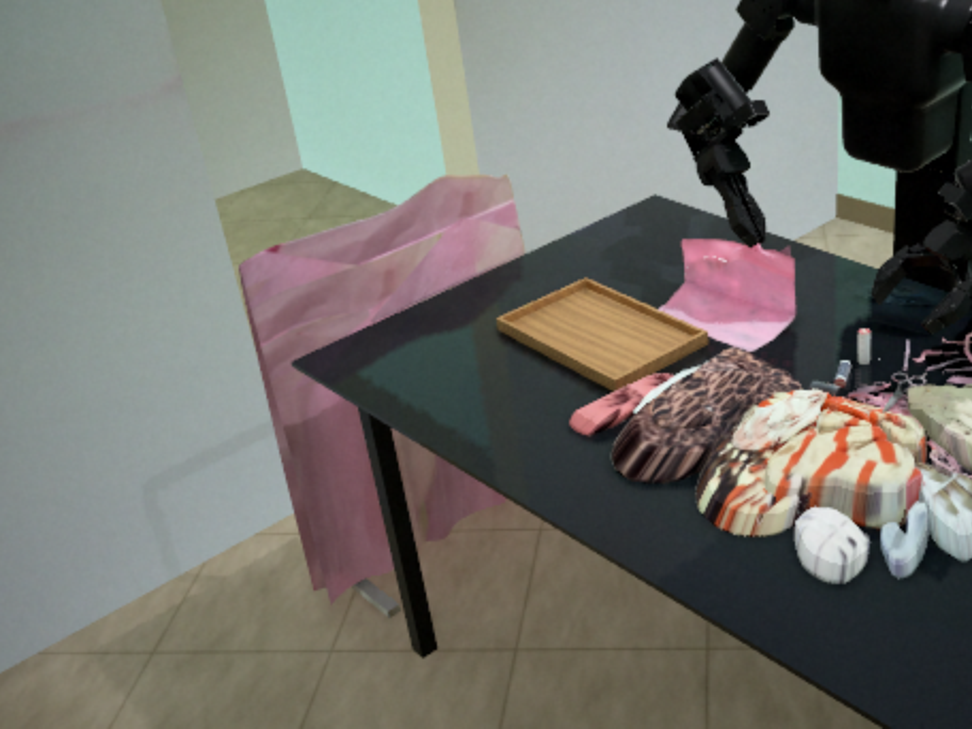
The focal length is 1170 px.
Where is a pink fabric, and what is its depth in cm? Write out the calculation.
Location: (751, 282)
Edges: (717, 340), (749, 247)
Apparent size = √((749 − 717)² + (340 − 247)²) = 98 px
Actual size ≈ 17.6 cm
Distance from the camera = focal length × actual size ÷ apparent size = 1170 × 17.6 ÷ 98 = 210.1 cm
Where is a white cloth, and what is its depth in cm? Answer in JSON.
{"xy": [938, 512], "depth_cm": 157.4}
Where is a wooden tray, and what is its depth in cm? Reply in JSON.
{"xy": [672, 350], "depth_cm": 202.6}
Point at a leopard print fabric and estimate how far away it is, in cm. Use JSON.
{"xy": [676, 418], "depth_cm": 180.7}
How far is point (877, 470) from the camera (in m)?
1.657
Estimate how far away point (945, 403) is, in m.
1.808
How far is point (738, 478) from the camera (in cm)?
169.2
